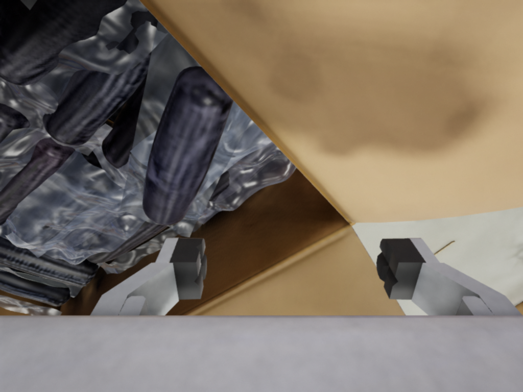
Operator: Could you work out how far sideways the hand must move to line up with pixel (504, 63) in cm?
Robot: Probably 7.1 centimeters to the right.
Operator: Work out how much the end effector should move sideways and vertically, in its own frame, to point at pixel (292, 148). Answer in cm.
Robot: Shift 0.5 centimeters to the right and 2.0 centimeters up.
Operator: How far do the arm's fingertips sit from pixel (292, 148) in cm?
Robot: Around 6.8 centimeters to pixel (292, 148).
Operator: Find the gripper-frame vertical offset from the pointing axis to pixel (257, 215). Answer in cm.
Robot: It's 8.4 centimeters down.
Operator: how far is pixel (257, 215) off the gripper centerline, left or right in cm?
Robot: Approximately 1.7 centimeters to the left.
